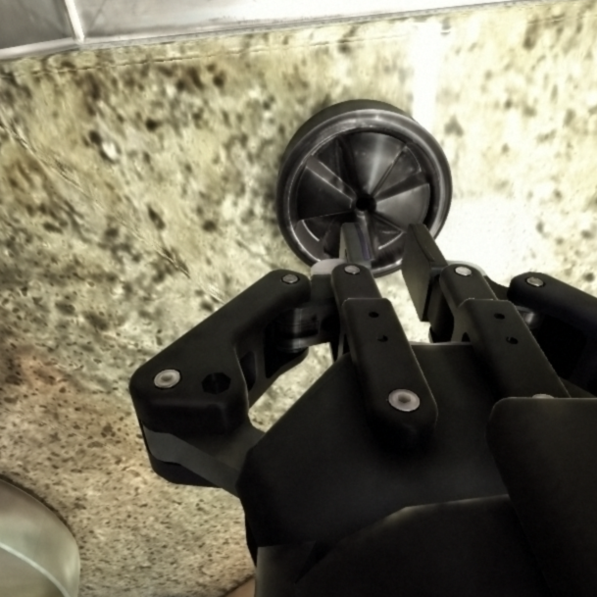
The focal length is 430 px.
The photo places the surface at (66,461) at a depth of 0.359 meters.
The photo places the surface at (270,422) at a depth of 0.331 meters.
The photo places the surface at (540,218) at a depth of 0.239 meters.
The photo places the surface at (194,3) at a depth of 0.315 meters.
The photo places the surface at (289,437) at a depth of 0.077 meters.
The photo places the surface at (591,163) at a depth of 0.223 meters.
